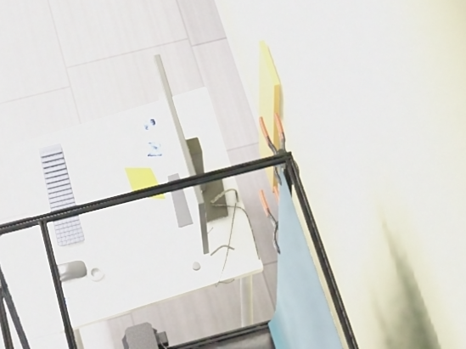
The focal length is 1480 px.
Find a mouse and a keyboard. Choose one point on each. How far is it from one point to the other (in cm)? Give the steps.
Mouse: at (79, 267), depth ≈ 459.4 cm
Keyboard: at (55, 166), depth ≈ 477.7 cm
Gap in the image plane ≈ 32.3 cm
Depth gap = 477.7 - 459.4 = 18.3 cm
Distance = √(gap in the image plane² + depth gap²) = √(32.3² + 18.3²) = 37.1 cm
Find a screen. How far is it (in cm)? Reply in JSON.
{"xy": [192, 157], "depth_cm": 453.9}
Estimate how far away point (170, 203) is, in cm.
473.2
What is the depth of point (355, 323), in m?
4.678
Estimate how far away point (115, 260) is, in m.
4.633
